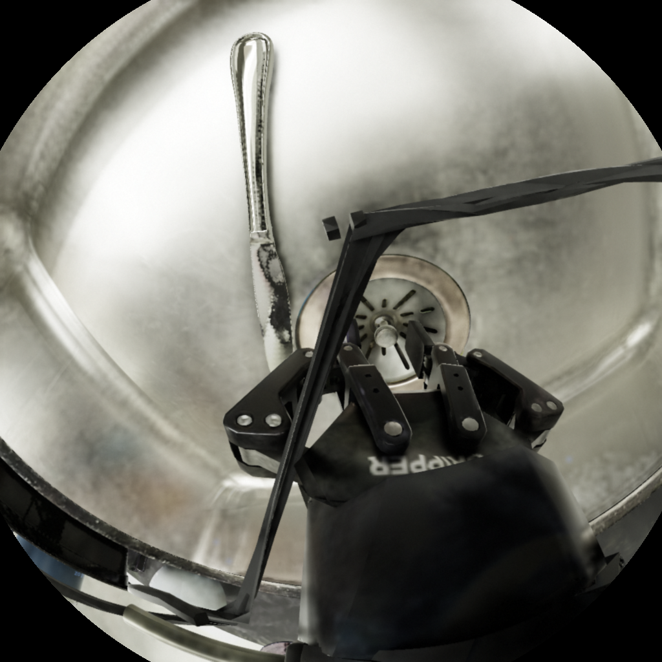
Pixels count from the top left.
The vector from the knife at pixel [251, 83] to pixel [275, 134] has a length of 3.0cm.
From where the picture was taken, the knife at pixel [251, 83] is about 7.4cm away.
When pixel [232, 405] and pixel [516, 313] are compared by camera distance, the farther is pixel [232, 405].
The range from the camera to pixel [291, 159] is 10.4cm.
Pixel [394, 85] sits 7.9cm from the camera.
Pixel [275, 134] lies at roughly 9.6cm from the camera.
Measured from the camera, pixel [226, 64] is 7.1cm away.
